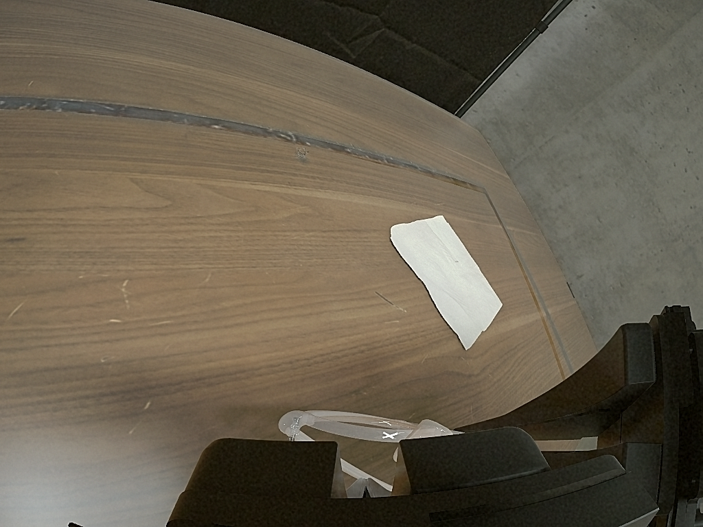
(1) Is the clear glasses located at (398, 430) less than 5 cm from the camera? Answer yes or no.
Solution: no
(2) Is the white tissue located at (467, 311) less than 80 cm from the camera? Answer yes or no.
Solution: yes
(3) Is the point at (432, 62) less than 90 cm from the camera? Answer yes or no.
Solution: yes
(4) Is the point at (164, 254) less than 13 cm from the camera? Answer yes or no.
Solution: no
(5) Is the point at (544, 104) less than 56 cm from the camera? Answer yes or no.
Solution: no
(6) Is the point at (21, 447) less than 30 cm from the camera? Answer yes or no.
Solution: yes
